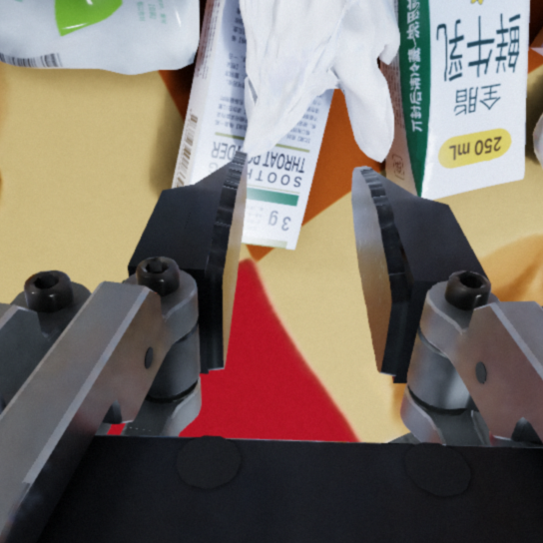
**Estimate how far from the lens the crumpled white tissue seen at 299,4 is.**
~17.3 centimetres

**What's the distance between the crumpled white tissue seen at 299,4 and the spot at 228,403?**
~21.0 centimetres

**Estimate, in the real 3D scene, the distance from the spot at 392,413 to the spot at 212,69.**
~22.9 centimetres

